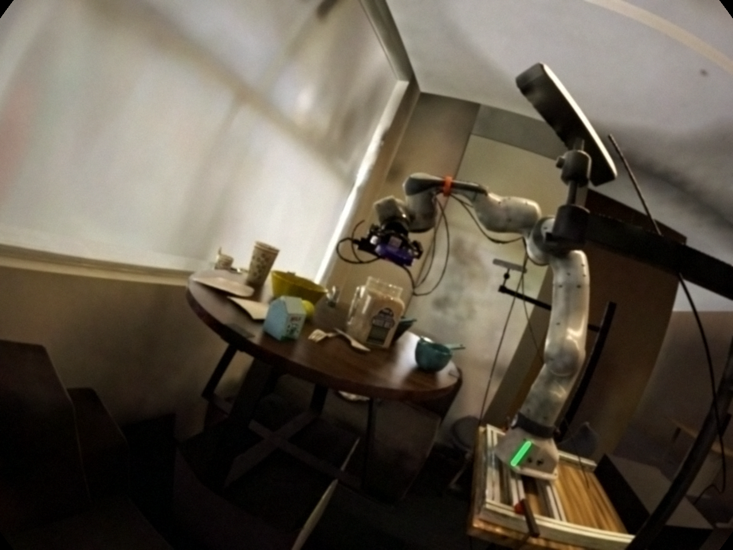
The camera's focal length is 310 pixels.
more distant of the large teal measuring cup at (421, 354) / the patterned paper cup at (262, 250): patterned paper cup
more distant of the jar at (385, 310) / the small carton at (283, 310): jar
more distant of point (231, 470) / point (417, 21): point (417, 21)
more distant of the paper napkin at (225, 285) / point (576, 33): point (576, 33)
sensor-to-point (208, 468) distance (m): 0.567
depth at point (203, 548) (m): 0.616
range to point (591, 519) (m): 0.491
